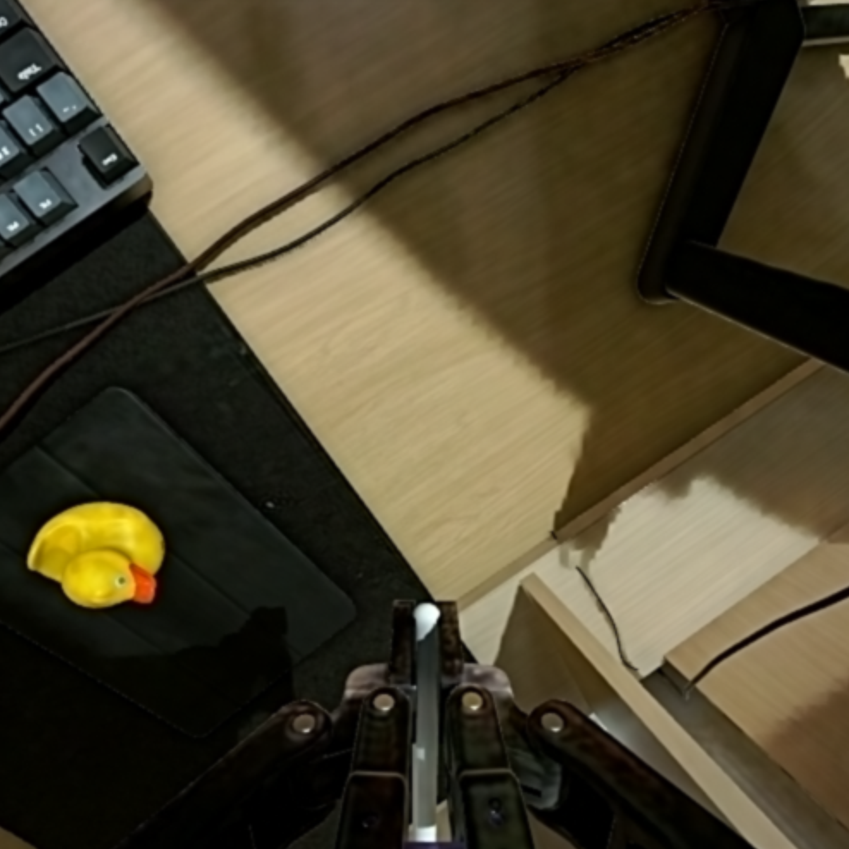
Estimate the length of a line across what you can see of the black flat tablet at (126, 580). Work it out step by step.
Physical size ≈ 25.0 cm
Edges: (6, 466), (251, 699)
Apparent size = √((251 - 6)² + (699 - 466)²) = 338 px
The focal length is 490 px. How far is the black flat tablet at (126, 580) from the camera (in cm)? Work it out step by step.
Depth = focal length × physical size / apparent size = 490 × 25.0 / 338 = 36.2 cm
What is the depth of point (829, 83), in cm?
38.4
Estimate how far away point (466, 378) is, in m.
0.387
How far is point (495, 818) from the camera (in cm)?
9.0
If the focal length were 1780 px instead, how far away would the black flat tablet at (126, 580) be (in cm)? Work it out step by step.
Depth = focal length × physical size / apparent size = 1780 × 25.0 / 338 = 131.7 cm
